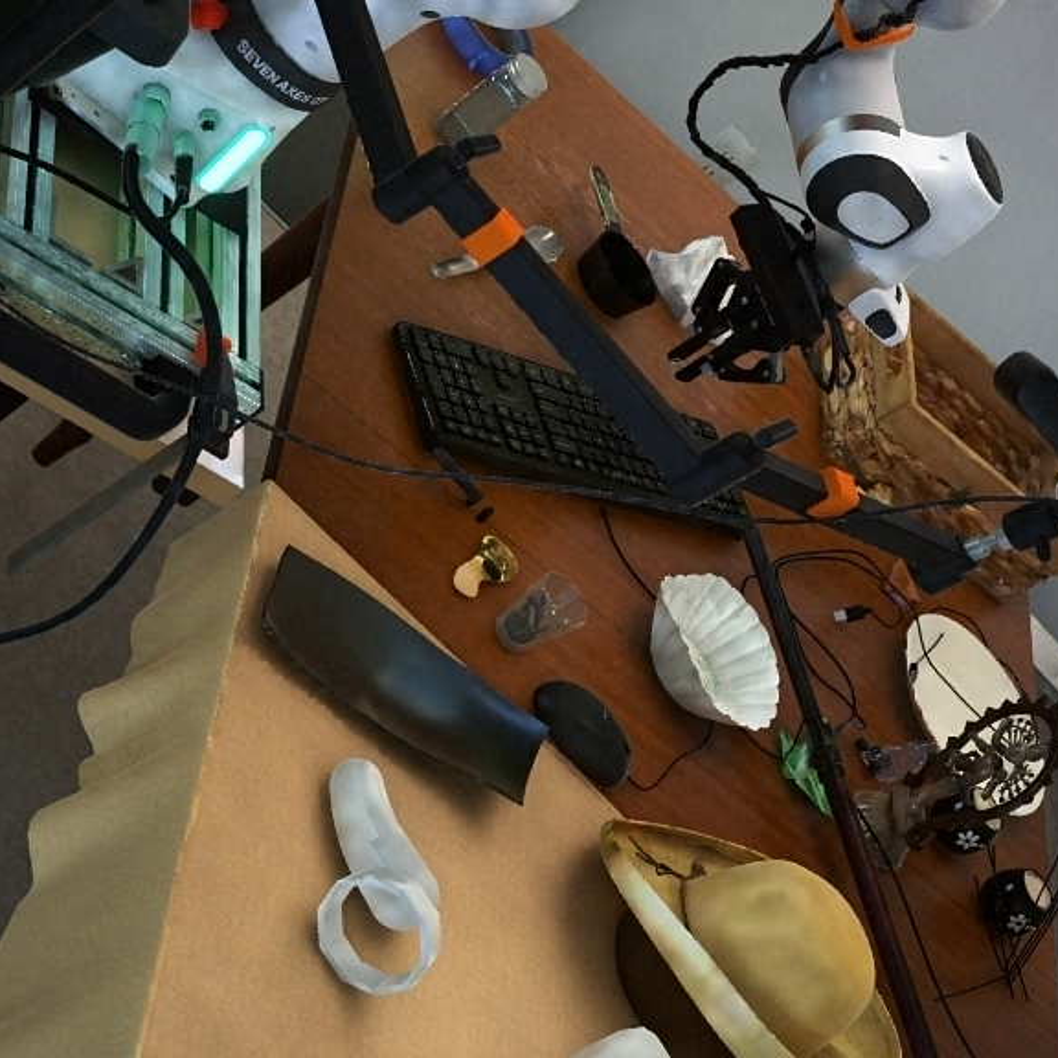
nearer the camera? the white fluted bowl at pixel (697, 607) or the black curved tray at pixel (445, 709)
(a) the white fluted bowl (b) the black curved tray
=> b
distance camera the black computer mouse at pixel (596, 735)
(a) 0.96 m (b) 2.11 m
=> b
What's your best estimate of how long the black computer mouse at pixel (596, 735) is?
(a) 0.10 m (b) 0.18 m
=> a
